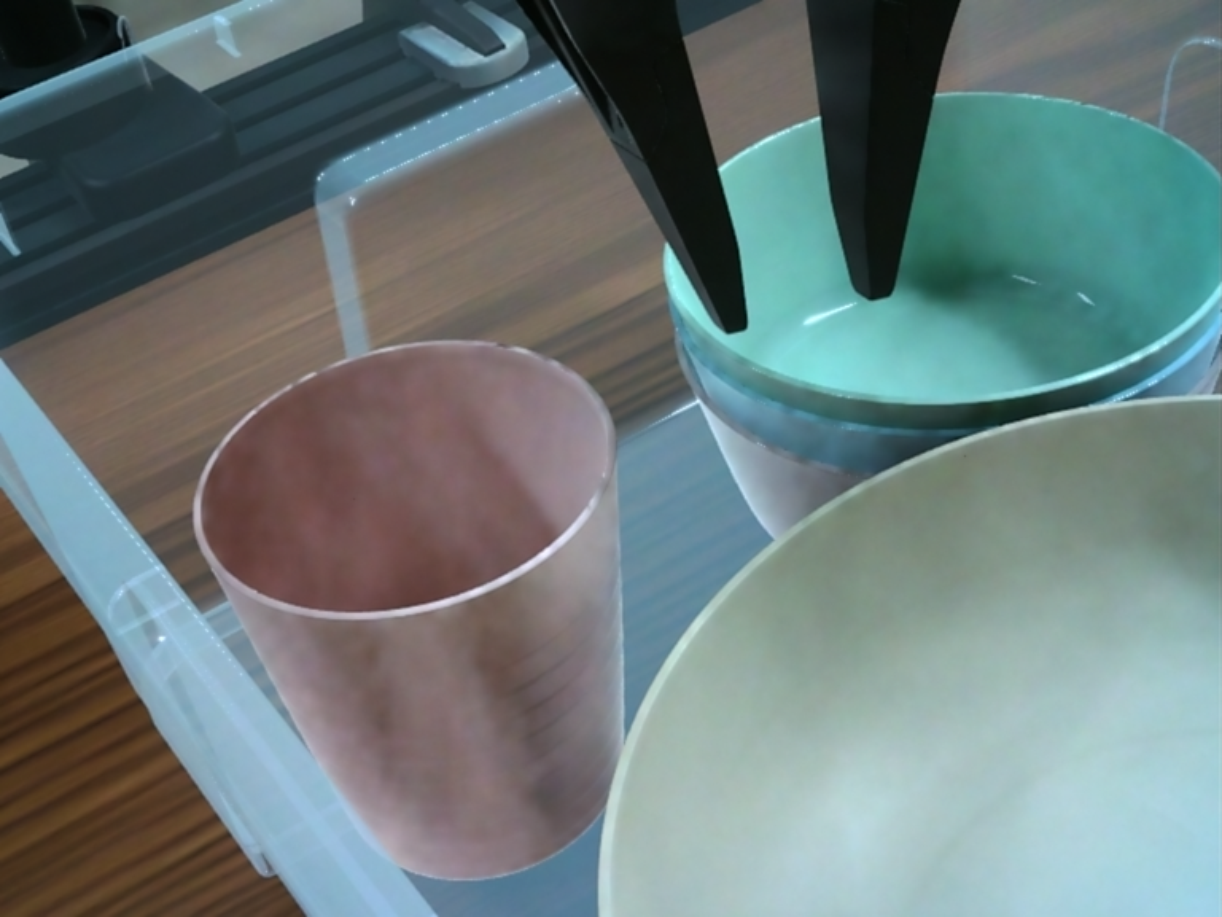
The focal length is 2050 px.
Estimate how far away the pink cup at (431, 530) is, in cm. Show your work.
Actual span ≈ 10.1 cm
Endpoints: (340, 361), (591, 825)
Apparent span = √((591 - 340)² + (825 - 361)²) = 528 px
Depth = focal length × actual span / apparent span = 2050 × 10.1 / 528 = 39.2 cm
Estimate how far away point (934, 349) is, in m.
0.473
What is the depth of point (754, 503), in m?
0.445
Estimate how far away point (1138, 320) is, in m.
0.465
